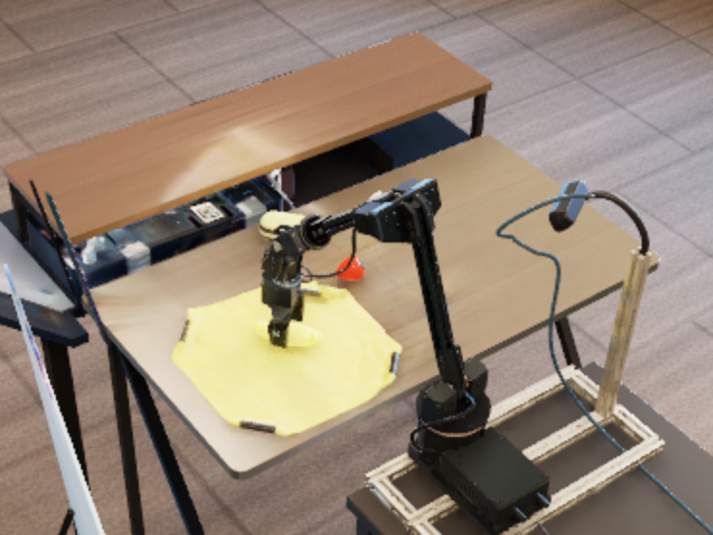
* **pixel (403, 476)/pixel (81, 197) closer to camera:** pixel (403, 476)
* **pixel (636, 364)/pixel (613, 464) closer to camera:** pixel (613, 464)
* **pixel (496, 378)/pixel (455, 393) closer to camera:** pixel (455, 393)
